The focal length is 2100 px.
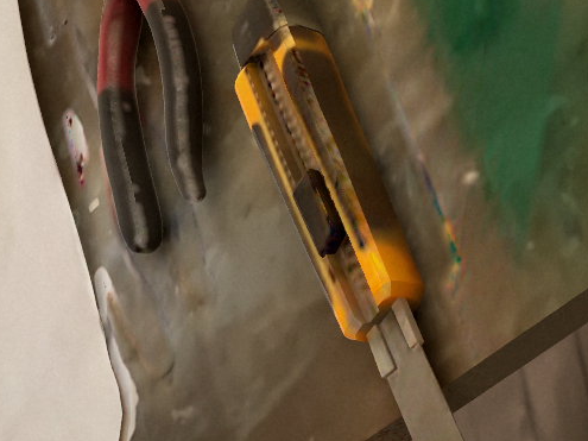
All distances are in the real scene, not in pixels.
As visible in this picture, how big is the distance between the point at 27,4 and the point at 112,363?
0.640ft

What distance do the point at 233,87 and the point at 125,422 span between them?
0.142 m

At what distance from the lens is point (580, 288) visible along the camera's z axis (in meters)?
0.661

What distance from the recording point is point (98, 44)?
2.987ft

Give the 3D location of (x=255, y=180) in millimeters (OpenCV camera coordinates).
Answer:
(-15, -16, 804)

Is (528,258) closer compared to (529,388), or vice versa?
(528,258)

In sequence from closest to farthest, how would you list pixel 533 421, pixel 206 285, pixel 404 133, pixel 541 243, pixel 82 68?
1. pixel 541 243
2. pixel 404 133
3. pixel 206 285
4. pixel 82 68
5. pixel 533 421

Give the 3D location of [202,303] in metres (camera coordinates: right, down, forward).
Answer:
(-0.036, 0.032, 0.818)

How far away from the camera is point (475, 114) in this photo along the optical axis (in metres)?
0.713

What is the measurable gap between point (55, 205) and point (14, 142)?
1.97 inches

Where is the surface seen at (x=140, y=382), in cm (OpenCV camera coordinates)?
(-6.2, 6.5, 84.2)

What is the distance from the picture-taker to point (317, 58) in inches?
30.19

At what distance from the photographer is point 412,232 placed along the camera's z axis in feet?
2.389

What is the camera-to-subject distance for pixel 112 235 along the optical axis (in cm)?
87.6

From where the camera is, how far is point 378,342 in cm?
71.5

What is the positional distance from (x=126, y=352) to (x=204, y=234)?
65mm

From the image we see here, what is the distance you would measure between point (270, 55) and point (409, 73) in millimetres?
62

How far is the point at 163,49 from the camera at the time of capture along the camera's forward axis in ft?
2.753

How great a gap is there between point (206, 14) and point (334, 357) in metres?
0.173

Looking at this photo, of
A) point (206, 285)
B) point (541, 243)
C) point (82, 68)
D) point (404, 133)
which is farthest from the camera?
point (82, 68)

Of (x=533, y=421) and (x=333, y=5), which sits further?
(x=533, y=421)

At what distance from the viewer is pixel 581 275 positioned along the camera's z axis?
0.662m

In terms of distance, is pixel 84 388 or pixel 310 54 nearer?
pixel 310 54
